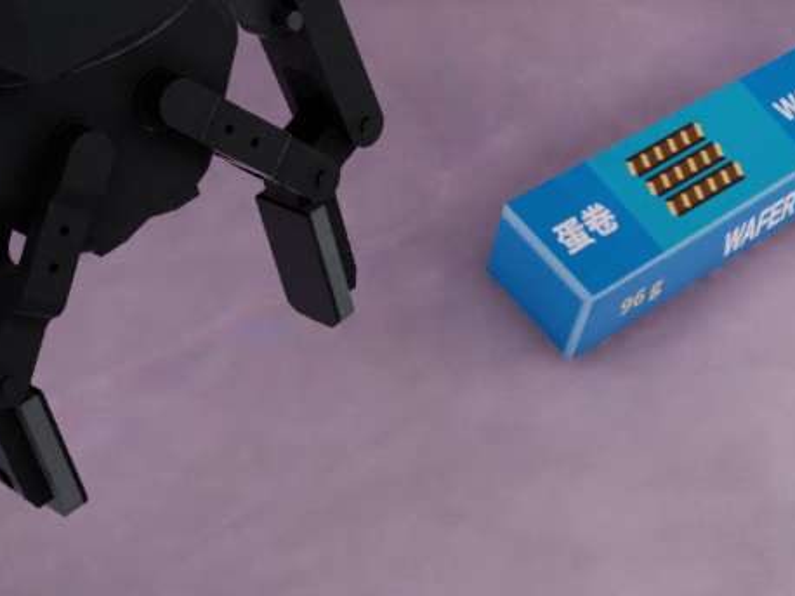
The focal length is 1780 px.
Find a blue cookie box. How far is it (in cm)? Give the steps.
Position in the image: (773, 136)
Opposite edges: (670, 115), (752, 244)
Span in pixels = √((752 - 670)² + (244 - 115)²) = 153 px
Actual span ≈ 6.7 cm
Depth = focal length · actual span / span in pixels = 1780 · 6.7 / 153 = 77.9 cm
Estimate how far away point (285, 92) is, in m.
0.476
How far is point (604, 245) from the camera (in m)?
0.698
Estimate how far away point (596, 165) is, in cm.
71.9
